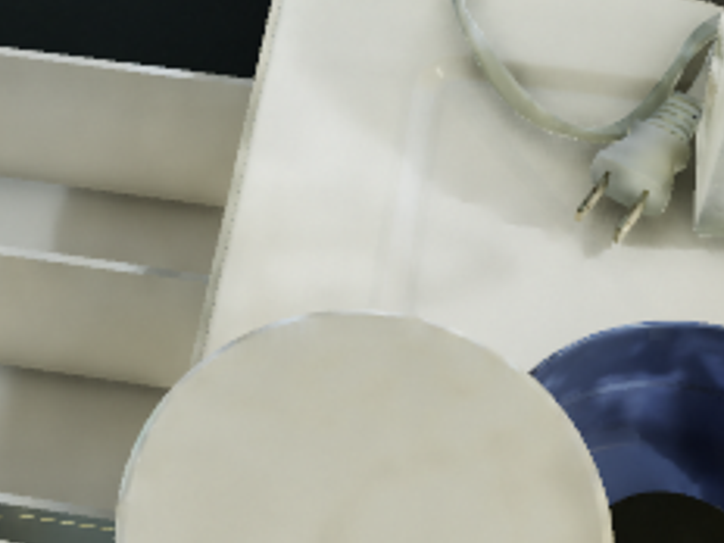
Q1. hey which is further back, the surface at (17,429) or the clothes iron power cord near (510,92)
Options: the clothes iron power cord near (510,92) | the surface at (17,429)
A1. the surface at (17,429)

Q2. How much more distant from the viewpoint is the surface at (42,441) than the surface at (706,98)?
Options: 1.7 inches | 6.5 inches | 0.9 inches | 3.3 inches
A2. 3.3 inches

Q3. What distance is the surface at (67,466) from the camera at?
Options: 10.4 inches | 22.3 inches
A3. 22.3 inches

Q4. distance camera the surface at (382,232)
Options: 18.7 inches | 39.9 inches
A4. 18.7 inches

Q5. For this image, determine the depth of the surface at (447,14).
Options: 20.5 inches | 9.2 inches | 13.8 inches
A5. 20.5 inches

Q6. Tell me the distance from the viewpoint to the surface at (572,213).
Options: 12.6 inches | 19.1 inches
A6. 19.1 inches

Q7. The surface at (382,232) from the clothes iron power cord near (510,92), distance?
Options: 3.6 inches | 2.4 inches
A7. 2.4 inches

